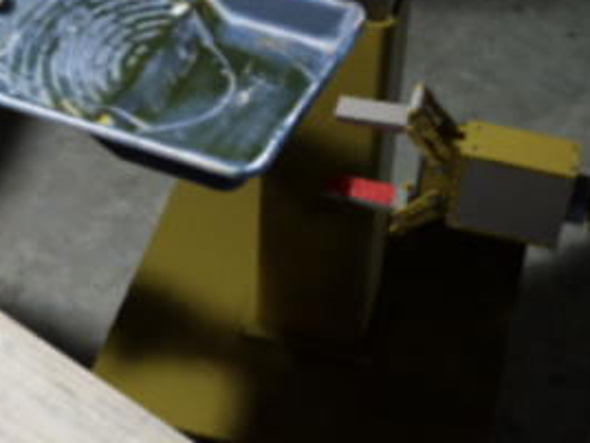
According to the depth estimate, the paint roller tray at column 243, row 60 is 1.45 m from the camera.
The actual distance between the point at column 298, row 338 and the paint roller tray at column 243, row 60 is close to 0.65 m.
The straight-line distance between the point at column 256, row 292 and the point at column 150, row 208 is 0.62 m.
